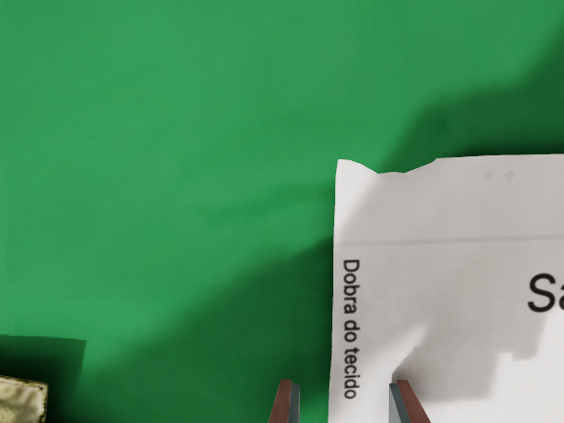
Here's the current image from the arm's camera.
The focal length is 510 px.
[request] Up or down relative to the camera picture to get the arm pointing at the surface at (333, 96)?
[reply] up
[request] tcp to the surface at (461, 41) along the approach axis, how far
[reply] 12 millimeters
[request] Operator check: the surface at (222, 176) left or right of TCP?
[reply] left
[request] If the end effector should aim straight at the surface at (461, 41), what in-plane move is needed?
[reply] 44 millimeters to the right and 137 millimeters up
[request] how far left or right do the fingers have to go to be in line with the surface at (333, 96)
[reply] 4 millimeters to the left
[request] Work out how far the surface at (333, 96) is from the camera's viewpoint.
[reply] 191 millimeters
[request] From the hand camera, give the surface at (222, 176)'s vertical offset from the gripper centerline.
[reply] 87 millimeters up
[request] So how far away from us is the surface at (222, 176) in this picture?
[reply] 192 millimeters
